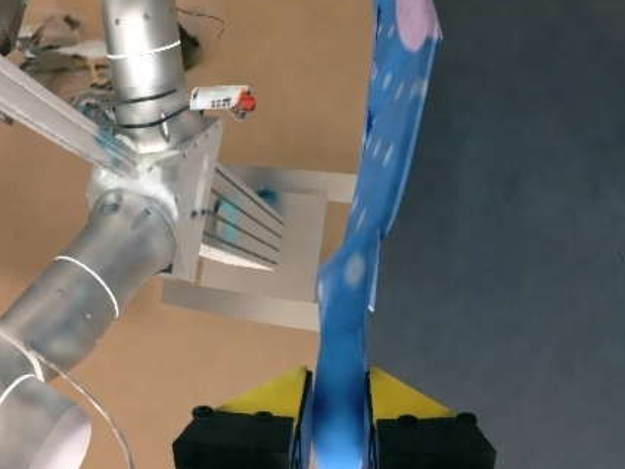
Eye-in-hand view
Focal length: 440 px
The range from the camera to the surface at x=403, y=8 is 19.9 centimeters.
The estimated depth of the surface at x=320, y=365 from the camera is 10.1 centimeters.
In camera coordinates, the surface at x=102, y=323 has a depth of 52.7 centimeters.
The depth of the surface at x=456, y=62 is 64.0 centimeters.
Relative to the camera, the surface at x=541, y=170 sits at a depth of 58.7 centimeters.
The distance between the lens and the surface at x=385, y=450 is 6.2 centimeters.
